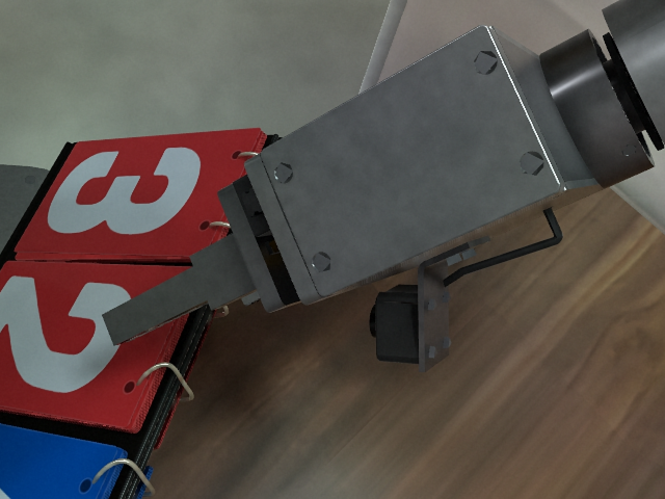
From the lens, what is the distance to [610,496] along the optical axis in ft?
1.710

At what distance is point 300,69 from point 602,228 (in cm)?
105.9

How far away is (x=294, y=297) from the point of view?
224 mm

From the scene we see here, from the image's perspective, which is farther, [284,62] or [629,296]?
[284,62]

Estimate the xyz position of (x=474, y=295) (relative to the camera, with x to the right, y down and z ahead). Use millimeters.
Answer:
(102, 33, 570)

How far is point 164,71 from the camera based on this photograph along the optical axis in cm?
151.8

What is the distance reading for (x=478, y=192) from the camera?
0.612 feet

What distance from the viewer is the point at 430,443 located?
0.515 meters

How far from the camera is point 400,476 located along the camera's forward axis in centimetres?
50.1

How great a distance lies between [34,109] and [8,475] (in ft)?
3.951

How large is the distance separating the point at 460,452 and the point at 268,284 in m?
0.337

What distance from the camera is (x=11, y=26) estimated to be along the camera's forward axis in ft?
4.922

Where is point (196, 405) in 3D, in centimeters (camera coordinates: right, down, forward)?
(-8.5, 9.8, 49.8)

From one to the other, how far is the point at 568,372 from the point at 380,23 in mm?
1255

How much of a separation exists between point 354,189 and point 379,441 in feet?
1.114

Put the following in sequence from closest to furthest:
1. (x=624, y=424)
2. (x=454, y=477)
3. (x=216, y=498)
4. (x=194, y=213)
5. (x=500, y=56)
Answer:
(x=500, y=56) < (x=194, y=213) < (x=216, y=498) < (x=454, y=477) < (x=624, y=424)

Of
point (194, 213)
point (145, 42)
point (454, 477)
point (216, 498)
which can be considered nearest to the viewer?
point (194, 213)

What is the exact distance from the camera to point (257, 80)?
154.9 cm

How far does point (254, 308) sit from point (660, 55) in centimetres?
36.4

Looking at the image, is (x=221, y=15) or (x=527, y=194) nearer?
(x=527, y=194)

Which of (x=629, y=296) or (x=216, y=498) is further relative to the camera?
(x=629, y=296)

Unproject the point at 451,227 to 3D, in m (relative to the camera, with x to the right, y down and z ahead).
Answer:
(0.028, -0.005, 0.190)

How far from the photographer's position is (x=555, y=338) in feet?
1.859
